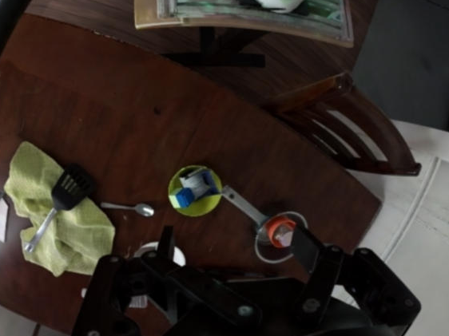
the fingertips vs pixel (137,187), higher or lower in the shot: lower
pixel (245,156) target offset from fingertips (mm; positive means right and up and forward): [99, 2, 396]
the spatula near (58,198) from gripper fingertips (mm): 449
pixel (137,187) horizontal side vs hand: left
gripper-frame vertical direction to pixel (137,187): down
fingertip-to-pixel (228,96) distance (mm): 409
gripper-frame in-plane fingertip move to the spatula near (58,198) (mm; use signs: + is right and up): [-336, -69]
